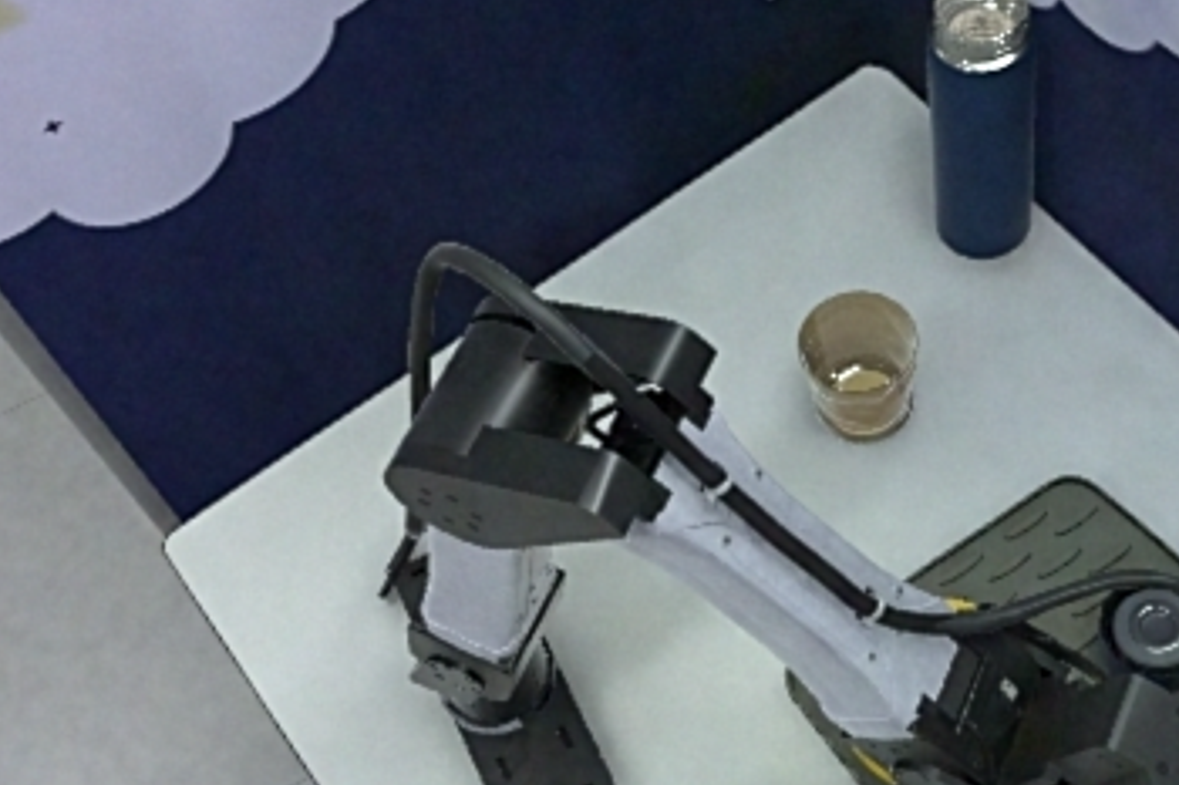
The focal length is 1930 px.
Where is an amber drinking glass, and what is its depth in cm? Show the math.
Location: (870, 395)
Edge pixels: (858, 289), (858, 443)
Apparent size = 443 - 289 = 154 px
Physical size: about 9.7 cm
Distance = focal length * physical size / apparent size = 1930 * 9.7 / 154 = 121.6 cm
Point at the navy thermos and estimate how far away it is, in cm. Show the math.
Location: (965, 102)
Edge pixels: (930, 114), (1033, 114)
Apparent size = 1033 - 930 = 103 px
Physical size: about 6.2 cm
Distance = focal length * physical size / apparent size = 1930 * 6.2 / 103 = 116.2 cm
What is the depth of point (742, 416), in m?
1.250
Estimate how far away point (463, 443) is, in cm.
78.8
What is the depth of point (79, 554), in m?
2.139
